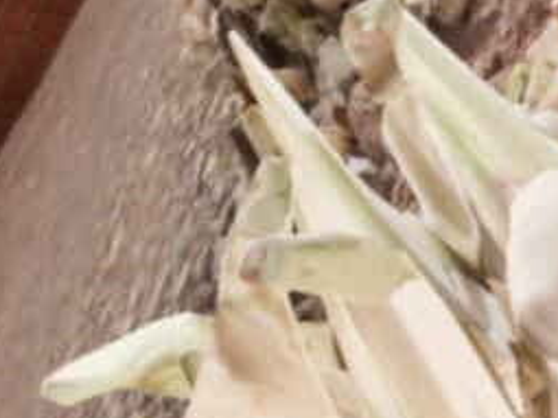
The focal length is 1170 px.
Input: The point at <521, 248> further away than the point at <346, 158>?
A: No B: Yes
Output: A
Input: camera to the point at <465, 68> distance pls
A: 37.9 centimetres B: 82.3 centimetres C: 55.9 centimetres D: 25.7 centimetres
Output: D
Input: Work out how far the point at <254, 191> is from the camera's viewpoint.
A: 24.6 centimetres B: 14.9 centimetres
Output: A
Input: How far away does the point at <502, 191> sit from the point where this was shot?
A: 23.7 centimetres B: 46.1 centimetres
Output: A
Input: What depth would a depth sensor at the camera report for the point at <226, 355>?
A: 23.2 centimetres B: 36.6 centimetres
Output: A
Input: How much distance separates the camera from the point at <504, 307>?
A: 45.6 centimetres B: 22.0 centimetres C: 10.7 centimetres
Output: B
